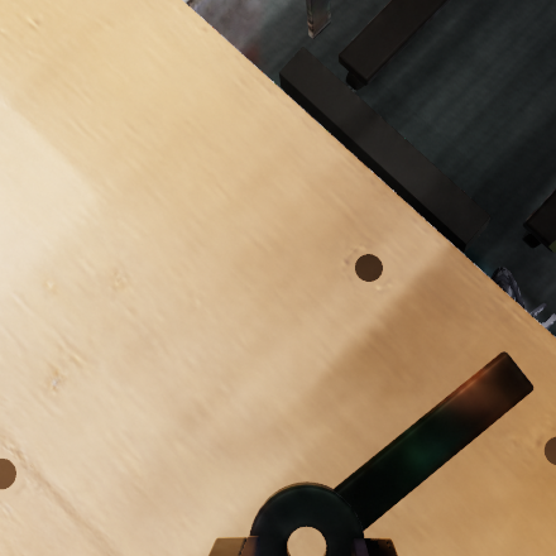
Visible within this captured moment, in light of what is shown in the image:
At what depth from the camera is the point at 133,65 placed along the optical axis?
201 mm

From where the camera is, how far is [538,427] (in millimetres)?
178

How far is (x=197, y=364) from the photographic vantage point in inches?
7.54

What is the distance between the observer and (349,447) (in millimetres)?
185

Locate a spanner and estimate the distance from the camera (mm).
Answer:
(394, 470), 96 mm

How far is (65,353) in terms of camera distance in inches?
7.74

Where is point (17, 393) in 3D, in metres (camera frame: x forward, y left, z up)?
(0.198, 0.082, -0.036)

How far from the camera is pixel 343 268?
0.19m

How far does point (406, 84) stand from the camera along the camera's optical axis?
3.457 feet

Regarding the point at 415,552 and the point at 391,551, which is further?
the point at 415,552

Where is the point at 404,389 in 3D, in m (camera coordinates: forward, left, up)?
(0.184, -0.040, -0.035)

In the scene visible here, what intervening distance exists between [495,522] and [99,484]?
0.12m

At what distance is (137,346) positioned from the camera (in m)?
0.19

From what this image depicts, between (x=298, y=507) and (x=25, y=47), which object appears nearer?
(x=298, y=507)

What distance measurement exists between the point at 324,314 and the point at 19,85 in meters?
0.13

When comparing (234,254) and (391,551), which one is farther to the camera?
(234,254)

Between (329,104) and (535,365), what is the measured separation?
850mm

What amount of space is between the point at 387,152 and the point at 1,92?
0.81 m
